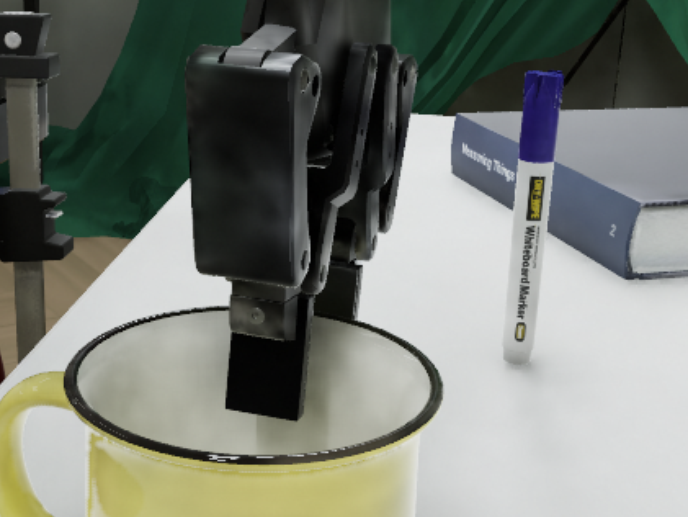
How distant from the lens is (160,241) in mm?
694

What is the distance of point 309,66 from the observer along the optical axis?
0.284 m

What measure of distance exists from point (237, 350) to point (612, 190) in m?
0.395

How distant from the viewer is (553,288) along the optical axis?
0.649 metres

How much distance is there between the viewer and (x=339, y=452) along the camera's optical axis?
271 mm

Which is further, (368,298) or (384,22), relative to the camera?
(368,298)

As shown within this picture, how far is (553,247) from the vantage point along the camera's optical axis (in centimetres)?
71.9

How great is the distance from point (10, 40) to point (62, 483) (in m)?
0.295

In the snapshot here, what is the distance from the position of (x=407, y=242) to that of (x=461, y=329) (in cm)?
13.7

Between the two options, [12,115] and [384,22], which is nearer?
[384,22]

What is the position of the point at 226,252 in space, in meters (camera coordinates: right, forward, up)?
(-0.029, 0.299, 0.001)

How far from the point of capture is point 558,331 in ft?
1.937

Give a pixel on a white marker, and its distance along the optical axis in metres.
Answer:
(533, 221), 0.524 metres

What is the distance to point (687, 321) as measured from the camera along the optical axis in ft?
2.008

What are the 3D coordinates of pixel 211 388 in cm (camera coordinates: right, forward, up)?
(-3.9, 35.4, -3.8)

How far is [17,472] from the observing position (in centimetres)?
34.2

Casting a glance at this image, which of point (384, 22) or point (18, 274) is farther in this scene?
point (18, 274)

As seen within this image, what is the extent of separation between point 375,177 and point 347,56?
48 millimetres
